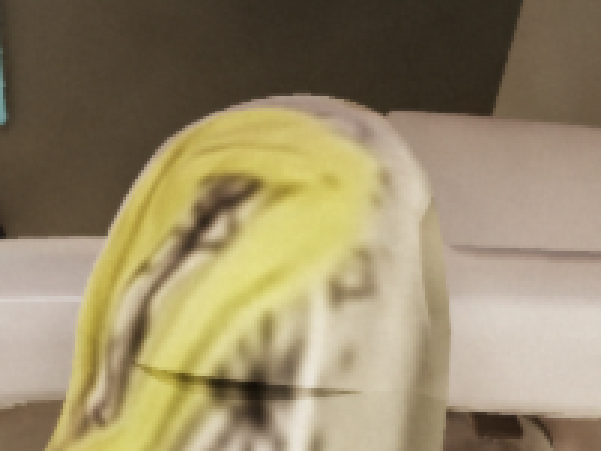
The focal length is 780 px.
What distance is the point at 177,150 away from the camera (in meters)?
0.13

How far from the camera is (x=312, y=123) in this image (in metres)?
0.12

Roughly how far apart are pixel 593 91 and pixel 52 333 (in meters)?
0.70

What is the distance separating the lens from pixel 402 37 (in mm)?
924

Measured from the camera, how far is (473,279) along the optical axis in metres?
0.17

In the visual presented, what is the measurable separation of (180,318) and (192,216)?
0.01m

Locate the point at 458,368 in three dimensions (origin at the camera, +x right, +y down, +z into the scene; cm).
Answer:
(3.2, 3.0, 16.9)

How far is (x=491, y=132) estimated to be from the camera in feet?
1.30

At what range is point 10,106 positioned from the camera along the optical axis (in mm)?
904

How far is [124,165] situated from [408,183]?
0.88 m

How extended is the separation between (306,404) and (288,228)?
0.03 metres

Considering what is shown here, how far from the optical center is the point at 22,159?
0.94 meters

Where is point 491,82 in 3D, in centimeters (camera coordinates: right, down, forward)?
(21.8, -16.6, 96.5)

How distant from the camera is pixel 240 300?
0.348 ft

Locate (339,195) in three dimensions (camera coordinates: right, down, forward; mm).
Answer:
(5, -4, 114)

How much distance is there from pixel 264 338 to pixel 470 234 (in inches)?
7.17

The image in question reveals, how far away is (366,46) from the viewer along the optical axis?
36.37 inches
